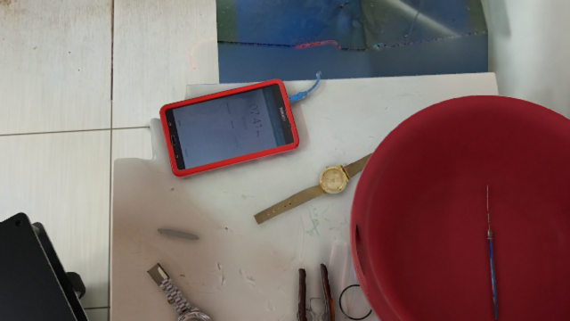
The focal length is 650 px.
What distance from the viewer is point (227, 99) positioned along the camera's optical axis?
0.94 metres

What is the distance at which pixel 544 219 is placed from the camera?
901 mm

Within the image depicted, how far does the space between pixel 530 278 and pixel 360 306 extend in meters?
0.23

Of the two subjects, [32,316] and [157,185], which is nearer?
[157,185]

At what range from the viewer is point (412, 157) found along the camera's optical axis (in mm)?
857

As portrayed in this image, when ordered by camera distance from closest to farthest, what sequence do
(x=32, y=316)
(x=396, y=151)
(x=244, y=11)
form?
(x=396, y=151) < (x=32, y=316) < (x=244, y=11)

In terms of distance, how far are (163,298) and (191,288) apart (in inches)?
1.57

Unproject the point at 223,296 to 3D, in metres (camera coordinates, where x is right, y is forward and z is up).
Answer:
(-0.082, 0.874, -0.182)

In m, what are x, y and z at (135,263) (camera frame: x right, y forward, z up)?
(-0.203, 0.885, -0.140)

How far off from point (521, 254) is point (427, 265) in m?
0.13

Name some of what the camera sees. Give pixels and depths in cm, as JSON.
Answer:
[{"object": "tablet", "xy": [254, 107], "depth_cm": 93.9}, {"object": "thin blue rod", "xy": [495, 302], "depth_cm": 86.7}, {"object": "gold watch", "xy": [338, 179], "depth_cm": 91.8}, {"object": "brown handled pliers", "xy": [330, 316], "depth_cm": 84.9}, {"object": "blue charging cable", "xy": [295, 97], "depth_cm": 94.5}, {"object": "silver watch", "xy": [163, 281], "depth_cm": 87.5}]

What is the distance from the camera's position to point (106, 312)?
1.57 meters

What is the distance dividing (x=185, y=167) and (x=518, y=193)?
468mm

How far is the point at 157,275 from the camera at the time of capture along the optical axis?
2.886 ft

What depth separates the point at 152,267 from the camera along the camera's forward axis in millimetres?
882

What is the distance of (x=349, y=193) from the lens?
3.013 feet

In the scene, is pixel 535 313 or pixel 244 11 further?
pixel 244 11

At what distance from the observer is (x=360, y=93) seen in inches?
37.99
